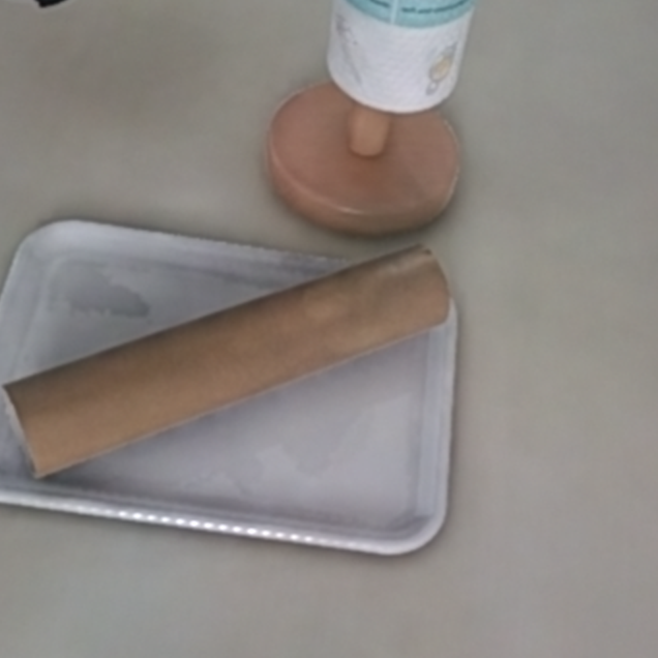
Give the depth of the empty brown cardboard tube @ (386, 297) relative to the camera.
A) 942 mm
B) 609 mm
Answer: B
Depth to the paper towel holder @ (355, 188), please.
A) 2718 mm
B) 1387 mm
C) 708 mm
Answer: C
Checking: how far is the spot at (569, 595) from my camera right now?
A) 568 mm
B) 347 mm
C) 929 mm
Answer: A
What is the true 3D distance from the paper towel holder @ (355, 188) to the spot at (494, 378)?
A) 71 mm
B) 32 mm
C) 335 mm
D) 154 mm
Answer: D
